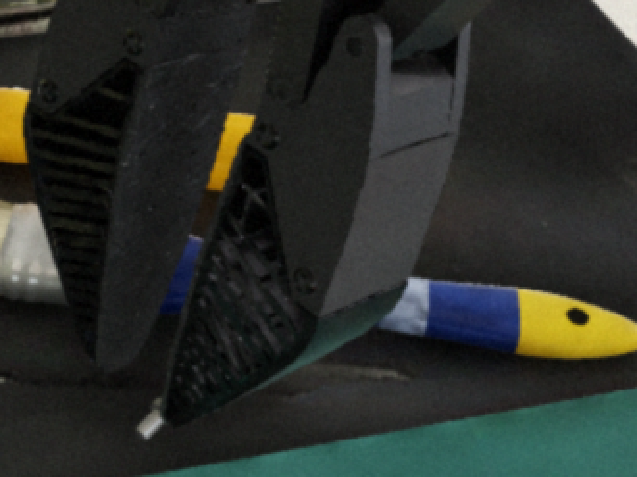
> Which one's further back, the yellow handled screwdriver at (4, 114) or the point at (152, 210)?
yellow handled screwdriver at (4, 114)
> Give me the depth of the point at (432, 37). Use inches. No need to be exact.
10
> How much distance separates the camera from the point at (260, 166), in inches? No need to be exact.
10
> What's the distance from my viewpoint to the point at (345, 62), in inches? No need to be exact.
9
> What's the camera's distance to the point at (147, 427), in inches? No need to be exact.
12
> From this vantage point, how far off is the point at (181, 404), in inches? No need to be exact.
11
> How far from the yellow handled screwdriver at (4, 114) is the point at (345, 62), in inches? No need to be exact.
5
